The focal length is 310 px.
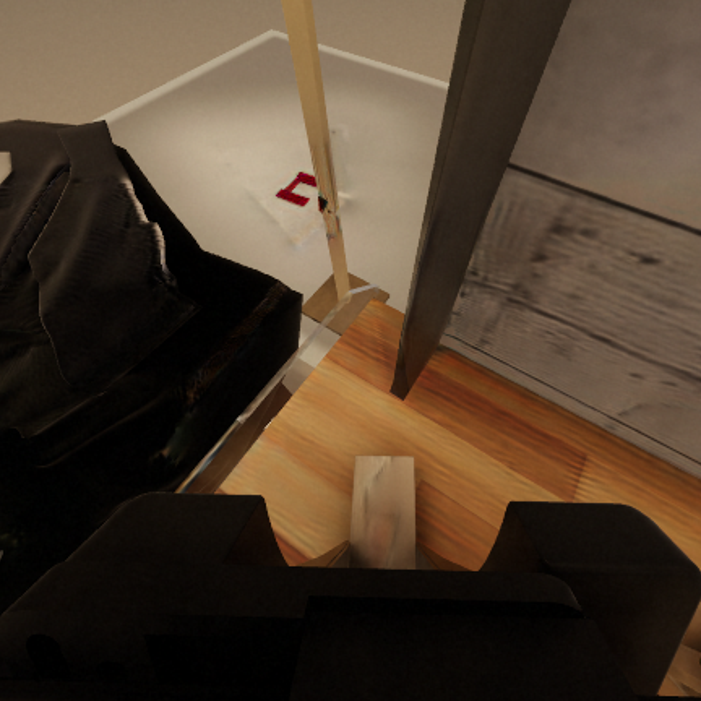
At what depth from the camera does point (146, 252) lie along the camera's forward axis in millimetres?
243

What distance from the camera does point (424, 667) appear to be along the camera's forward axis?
2.7cm

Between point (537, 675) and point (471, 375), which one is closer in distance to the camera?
point (537, 675)

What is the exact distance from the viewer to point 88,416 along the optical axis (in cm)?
25.2

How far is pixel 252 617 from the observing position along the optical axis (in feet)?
0.103

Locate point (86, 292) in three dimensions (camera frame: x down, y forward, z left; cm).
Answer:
(-3.6, 22.4, 16.5)

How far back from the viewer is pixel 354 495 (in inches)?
5.68

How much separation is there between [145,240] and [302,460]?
0.200 metres

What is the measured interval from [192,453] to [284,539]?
0.867ft

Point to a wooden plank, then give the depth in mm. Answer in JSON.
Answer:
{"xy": [388, 515], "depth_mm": 138}

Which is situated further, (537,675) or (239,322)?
(239,322)

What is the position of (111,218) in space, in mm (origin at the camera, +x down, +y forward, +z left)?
(-101, 264, 177)

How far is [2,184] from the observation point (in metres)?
0.325

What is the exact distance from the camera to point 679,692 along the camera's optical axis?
98 mm

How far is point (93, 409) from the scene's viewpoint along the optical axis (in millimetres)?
253

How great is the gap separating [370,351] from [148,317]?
0.149 metres

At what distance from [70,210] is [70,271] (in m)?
0.084
